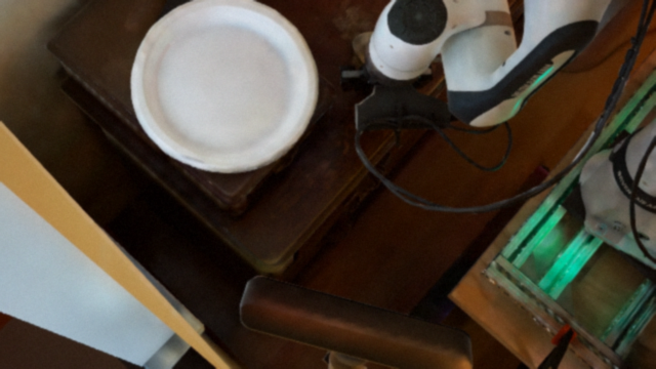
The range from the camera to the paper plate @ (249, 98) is 114.2 cm.
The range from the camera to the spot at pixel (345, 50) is 133.2 cm.
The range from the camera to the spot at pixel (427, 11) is 94.1 cm.
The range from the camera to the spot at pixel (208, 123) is 112.5 cm.
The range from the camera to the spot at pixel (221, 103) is 113.5 cm.
